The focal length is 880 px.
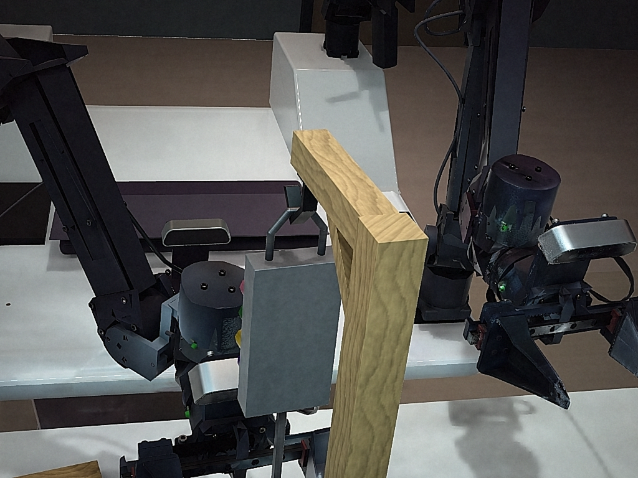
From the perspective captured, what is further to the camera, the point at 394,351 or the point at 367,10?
the point at 367,10

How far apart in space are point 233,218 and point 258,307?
2.389 ft

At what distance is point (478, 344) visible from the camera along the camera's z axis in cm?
70.8

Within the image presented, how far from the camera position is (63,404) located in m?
1.130

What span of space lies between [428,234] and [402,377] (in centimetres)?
63.8

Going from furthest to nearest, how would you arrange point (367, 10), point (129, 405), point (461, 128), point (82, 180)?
point (367, 10) > point (129, 405) > point (461, 128) > point (82, 180)

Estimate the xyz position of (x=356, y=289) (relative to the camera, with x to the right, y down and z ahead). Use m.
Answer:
(0.016, 0.021, 0.370)

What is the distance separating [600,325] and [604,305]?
0.066 feet

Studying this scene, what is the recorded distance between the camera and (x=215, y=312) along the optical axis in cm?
65.8

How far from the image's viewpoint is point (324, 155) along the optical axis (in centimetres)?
41.4

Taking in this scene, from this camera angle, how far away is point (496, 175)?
75.3 centimetres

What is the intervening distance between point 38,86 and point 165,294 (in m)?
0.197

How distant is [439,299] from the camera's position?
106.3 centimetres

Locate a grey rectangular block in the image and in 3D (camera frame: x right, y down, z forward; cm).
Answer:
(292, 359), at (-1.5, 6.9, 50.4)

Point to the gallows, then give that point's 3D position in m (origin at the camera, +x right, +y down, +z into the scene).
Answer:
[369,355], at (0.021, 0.049, 0.372)

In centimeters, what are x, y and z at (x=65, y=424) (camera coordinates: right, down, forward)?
(-33.0, 24.1, 114.9)

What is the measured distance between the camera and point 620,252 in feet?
2.278

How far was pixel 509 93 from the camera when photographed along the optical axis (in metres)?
0.870

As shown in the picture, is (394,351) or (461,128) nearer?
(394,351)
